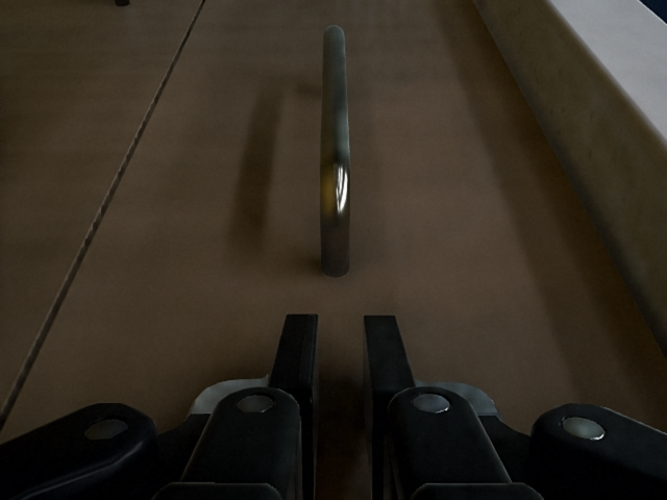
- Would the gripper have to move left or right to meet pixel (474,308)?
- right
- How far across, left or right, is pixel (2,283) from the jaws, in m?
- left: 0.093 m
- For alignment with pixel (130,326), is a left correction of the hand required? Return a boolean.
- true
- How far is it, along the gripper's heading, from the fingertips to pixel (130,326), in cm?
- approx. 1.8 cm
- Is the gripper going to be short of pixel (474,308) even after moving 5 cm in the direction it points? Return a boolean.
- false
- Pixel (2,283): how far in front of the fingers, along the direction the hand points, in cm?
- approx. 3.1 cm
